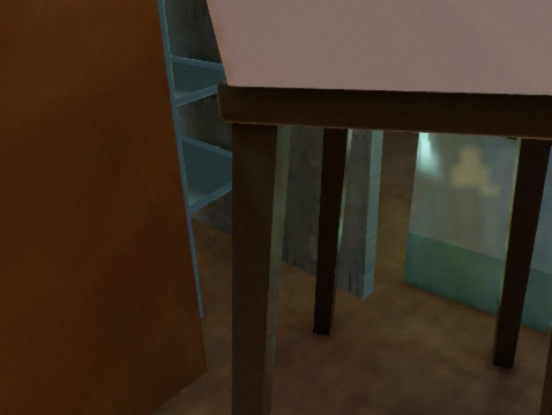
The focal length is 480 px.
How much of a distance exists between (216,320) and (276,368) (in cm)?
15.5

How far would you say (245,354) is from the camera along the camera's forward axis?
0.39 meters

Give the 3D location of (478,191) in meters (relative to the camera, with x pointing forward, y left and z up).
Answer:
(0.733, -0.313, 0.025)

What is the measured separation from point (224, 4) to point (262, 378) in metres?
0.28

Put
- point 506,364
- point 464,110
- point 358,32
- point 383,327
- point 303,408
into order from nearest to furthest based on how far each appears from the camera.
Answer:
point 358,32
point 464,110
point 303,408
point 506,364
point 383,327

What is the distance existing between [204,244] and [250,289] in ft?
2.30

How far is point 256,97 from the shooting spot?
0.983 ft

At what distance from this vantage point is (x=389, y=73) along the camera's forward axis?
0.798 feet

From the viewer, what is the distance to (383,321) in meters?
0.78

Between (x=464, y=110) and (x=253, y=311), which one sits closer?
(x=464, y=110)

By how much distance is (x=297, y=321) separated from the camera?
2.590 feet

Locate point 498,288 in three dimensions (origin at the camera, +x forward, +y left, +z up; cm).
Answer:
(76.4, -36.1, -13.2)

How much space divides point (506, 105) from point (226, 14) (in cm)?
15.6

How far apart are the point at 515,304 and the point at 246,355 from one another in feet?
1.35

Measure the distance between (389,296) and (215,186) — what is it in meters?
0.36

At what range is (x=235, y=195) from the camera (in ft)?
1.11

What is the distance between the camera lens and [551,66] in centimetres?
21.8

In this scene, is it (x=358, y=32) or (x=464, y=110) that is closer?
(x=358, y=32)

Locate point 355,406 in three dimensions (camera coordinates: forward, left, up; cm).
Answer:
(62.1, -10.5, -26.4)

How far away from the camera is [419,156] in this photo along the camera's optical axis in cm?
77.9

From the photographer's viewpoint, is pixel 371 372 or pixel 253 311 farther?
pixel 371 372

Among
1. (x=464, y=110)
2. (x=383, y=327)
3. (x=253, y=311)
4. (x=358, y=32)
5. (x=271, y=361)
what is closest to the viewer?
(x=358, y=32)

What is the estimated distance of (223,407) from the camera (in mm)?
629
